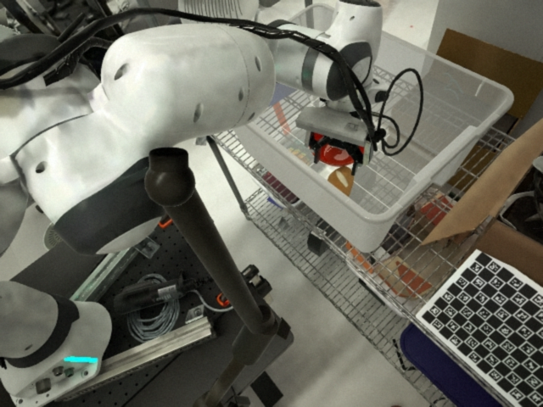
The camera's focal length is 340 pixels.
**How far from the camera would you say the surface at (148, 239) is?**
84.9 cm

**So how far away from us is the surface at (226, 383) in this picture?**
41.1 cm

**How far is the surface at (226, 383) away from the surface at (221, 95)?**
32.8 cm

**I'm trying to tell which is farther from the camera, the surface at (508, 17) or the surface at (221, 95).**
The surface at (508, 17)

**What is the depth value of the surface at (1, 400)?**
74.2 cm

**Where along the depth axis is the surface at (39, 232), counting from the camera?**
191.2 cm

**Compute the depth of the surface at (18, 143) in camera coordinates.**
28.6 cm

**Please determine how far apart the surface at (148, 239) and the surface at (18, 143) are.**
58.7 cm

